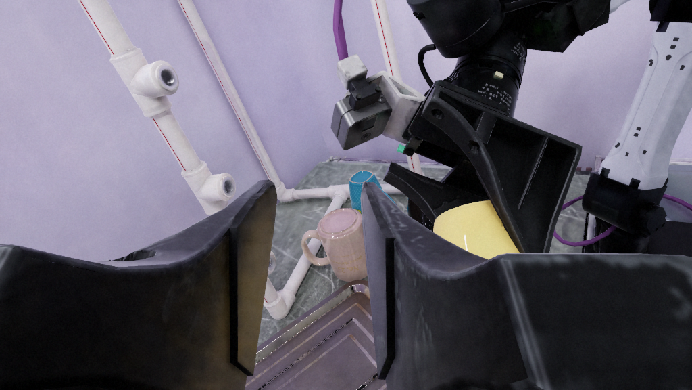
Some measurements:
**Relative to the camera, is point 69,109 nearer than point 272,126? (yes/no)**
yes

**Relative to the camera, is point 284,170 nearer than point 325,298? (yes/no)**
no

**Relative to the camera, is point 380,264 nearer than point 267,191? (yes/no)**
yes

**In three-dimensional space, how far apart are point 613,355 and point 284,170 in meters?**
It comes to 1.027 meters.

**what depth is point 613,355 at
Give it in meters.**
I'd say 0.031 meters.

